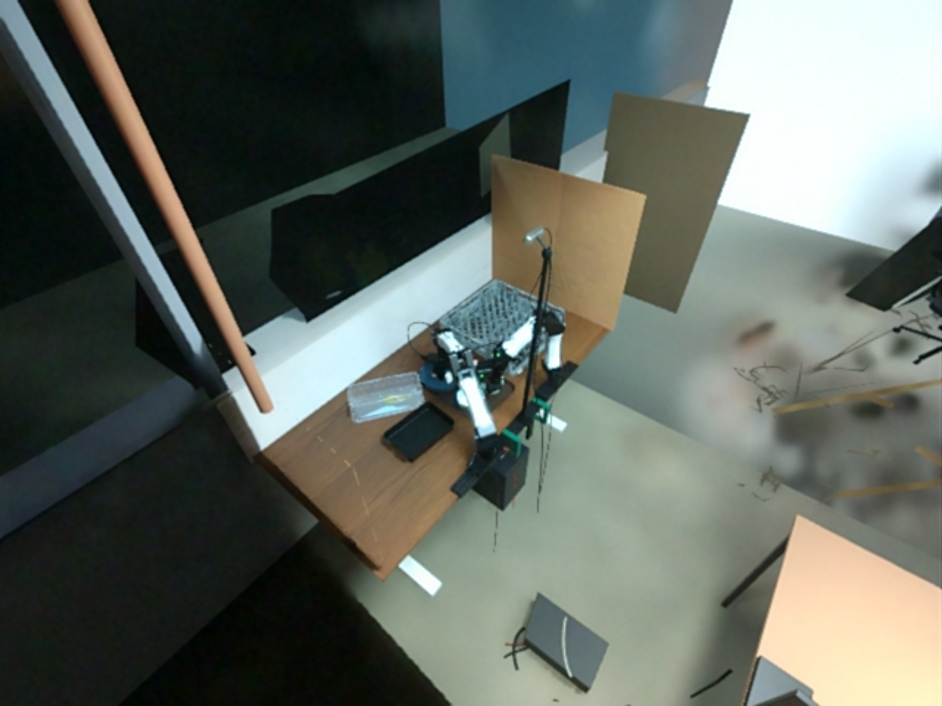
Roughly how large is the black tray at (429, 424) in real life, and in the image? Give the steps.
Physical size ≈ 26.6 cm
Edges: (395, 450), (443, 411)
Size in the image = √((443 - 395)² + (450 - 411)²) = 62 px
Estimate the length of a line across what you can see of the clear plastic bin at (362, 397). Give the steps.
Physical size ≈ 32.9 cm
Edges: (349, 402), (421, 388)
Size in the image = √((421 - 349)² + (402 - 388)²) = 73 px
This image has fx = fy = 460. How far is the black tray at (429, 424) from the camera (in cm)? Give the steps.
Depth = focal length × physical size / size in the image = 460 × 26.6 / 62 = 197.4 cm
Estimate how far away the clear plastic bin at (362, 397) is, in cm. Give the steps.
Depth = focal length × physical size / size in the image = 460 × 32.9 / 73 = 207.3 cm
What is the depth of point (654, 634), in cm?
209.4
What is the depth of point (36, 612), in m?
1.479
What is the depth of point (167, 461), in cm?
161.7
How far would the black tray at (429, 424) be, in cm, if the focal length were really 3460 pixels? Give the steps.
Depth = focal length × physical size / size in the image = 3460 × 26.6 / 62 = 1484.5 cm
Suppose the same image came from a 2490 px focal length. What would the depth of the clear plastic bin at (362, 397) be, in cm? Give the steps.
Depth = focal length × physical size / size in the image = 2490 × 32.9 / 73 = 1122.2 cm
